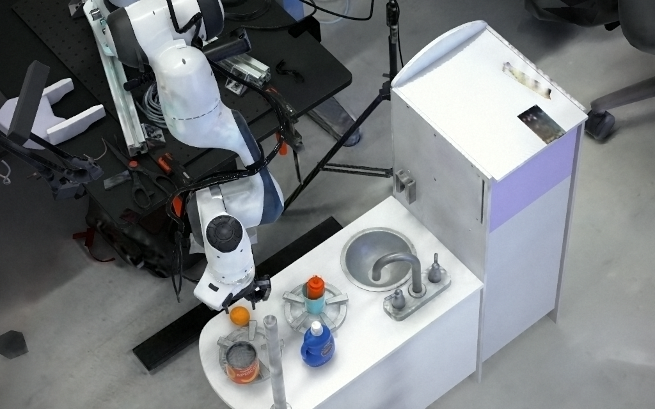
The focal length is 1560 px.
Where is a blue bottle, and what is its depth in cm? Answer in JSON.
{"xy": [315, 352], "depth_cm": 314.8}
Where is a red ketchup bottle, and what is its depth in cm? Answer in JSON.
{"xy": [315, 287], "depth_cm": 318.1}
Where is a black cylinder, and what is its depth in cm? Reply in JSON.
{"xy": [224, 43], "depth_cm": 324.8}
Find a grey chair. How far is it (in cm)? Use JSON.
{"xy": [602, 119], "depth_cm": 400.5}
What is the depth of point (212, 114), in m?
2.82
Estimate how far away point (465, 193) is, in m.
3.11
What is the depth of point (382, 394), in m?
3.35
